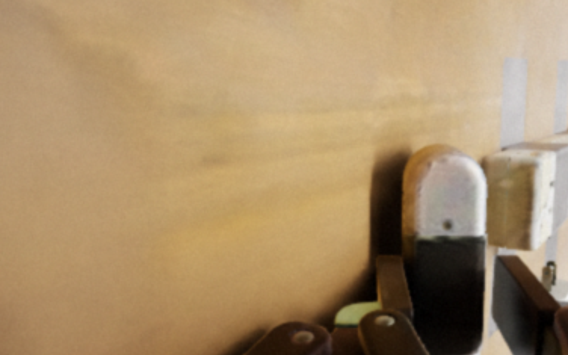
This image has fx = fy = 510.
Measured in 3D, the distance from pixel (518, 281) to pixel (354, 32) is 8.0 cm.
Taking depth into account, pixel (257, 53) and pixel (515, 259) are 9.6 cm apart.
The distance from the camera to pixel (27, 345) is 7.7 cm.
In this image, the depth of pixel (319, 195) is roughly 12.9 cm.
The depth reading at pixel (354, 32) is 13.6 cm.
